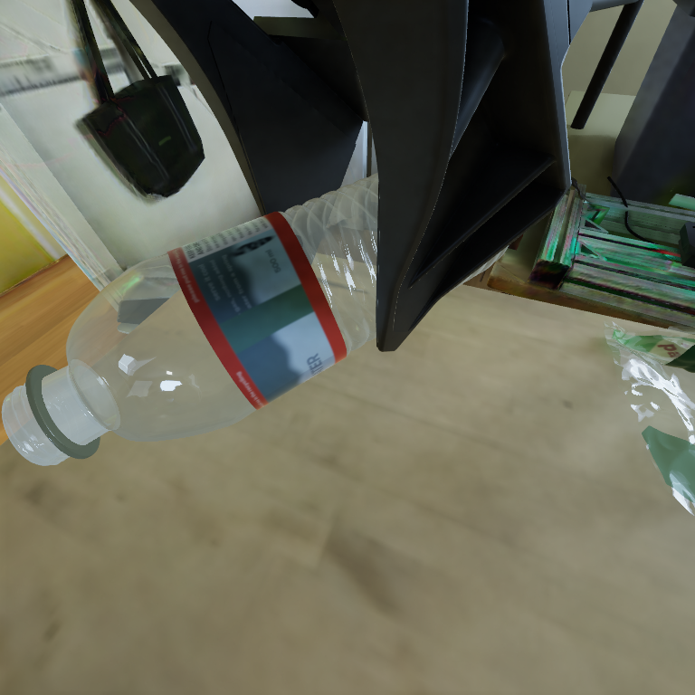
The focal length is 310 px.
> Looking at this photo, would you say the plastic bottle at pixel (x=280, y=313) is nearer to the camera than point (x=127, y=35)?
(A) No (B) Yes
B
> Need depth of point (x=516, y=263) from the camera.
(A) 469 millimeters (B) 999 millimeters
A
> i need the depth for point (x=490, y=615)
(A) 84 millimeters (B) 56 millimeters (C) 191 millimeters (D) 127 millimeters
D
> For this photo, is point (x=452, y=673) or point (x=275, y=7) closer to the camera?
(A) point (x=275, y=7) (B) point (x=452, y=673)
B
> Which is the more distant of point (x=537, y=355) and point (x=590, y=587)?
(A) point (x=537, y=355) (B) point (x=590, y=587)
A
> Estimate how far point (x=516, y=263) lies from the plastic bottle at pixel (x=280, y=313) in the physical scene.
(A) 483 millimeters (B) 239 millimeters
A
